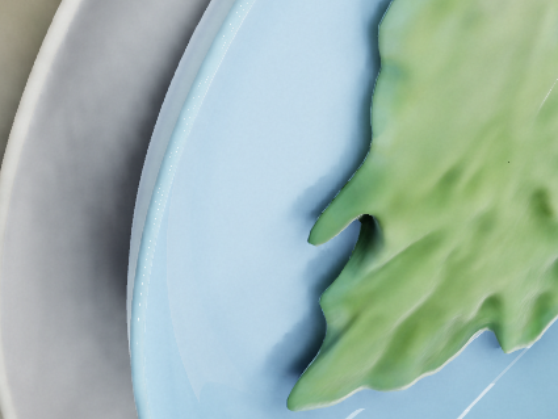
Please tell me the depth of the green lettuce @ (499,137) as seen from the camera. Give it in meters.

0.174 meters

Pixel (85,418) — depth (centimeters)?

15.3 centimeters

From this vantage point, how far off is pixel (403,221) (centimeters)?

16.8 centimeters

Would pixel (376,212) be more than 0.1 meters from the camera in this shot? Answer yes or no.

yes

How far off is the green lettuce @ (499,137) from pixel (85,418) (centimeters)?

11.3 centimeters

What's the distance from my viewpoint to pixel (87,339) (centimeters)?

14.9 centimeters

